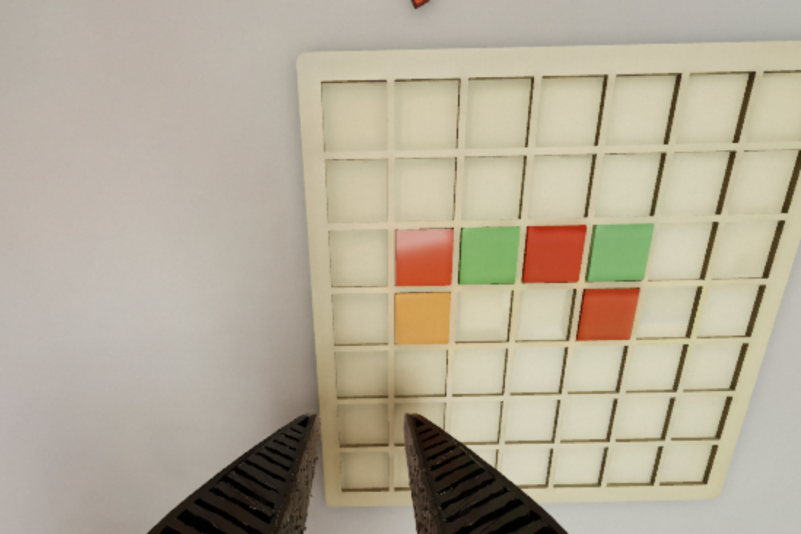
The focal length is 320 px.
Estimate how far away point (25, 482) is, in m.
0.181
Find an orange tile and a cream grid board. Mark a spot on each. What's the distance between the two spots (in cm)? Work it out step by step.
Orange tile: at (419, 317), depth ≈ 15.0 cm
Cream grid board: at (664, 162), depth ≈ 13.5 cm
Gap in the image plane ≈ 12.0 cm
Depth gap = 15.0 - 13.5 = 1.5 cm
Distance = √(gap in the image plane² + depth gap²) = √(12.0² + 1.5²) = 12.1 cm
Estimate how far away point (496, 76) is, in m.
0.126
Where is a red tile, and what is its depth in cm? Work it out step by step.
Location: (540, 256)
Opposite edges: (524, 253), (582, 253)
Size in the image = 582 - 524 = 58 px
Actual size ≈ 2.6 cm
Distance = focal length · actual size / size in the image = 320 · 2.6 / 58 = 14.3 cm
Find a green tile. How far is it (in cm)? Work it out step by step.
Location: (606, 264)
Opposite edges: (589, 252), (649, 252)
Size in the image = 649 - 589 = 60 px
Actual size ≈ 2.7 cm
Distance = focal length · actual size / size in the image = 320 · 2.7 / 60 = 14.4 cm
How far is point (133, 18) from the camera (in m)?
0.125
